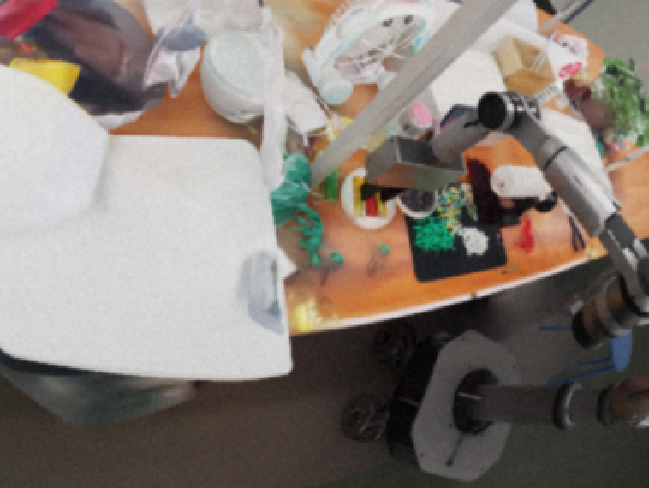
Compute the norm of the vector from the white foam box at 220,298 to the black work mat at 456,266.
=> approximately 0.527 m
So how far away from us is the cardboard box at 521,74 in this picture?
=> approximately 0.857 m
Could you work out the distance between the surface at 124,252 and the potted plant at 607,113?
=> approximately 1.567 m
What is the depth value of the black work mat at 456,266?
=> approximately 0.794 m
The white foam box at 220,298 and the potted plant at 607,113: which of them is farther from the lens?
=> the potted plant
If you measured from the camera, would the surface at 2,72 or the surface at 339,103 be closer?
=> the surface at 2,72
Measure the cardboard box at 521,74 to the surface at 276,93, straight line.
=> approximately 0.728 m
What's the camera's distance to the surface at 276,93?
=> approximately 0.482 m
